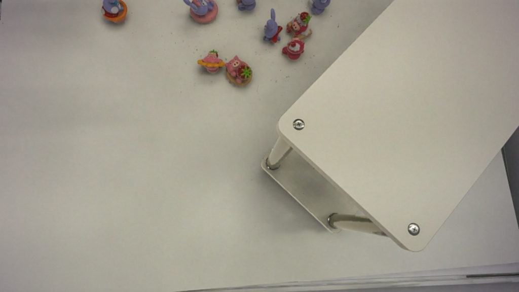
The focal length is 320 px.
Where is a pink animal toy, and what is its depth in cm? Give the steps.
Location: (238, 76)
Edge pixels: (227, 62), (249, 82)
Size in pixels = sqrt((249 - 227)^2 + (82 - 62)^2) = 30 px
Real size ≈ 6.4 cm
Depth = focal length * real size / size in pixels = 320 * 6.4 / 30 = 68.3 cm
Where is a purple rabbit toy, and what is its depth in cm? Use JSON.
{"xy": [109, 7], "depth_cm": 68.0}
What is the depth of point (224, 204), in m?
0.67
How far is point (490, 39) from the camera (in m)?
0.38
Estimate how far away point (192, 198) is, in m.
0.67
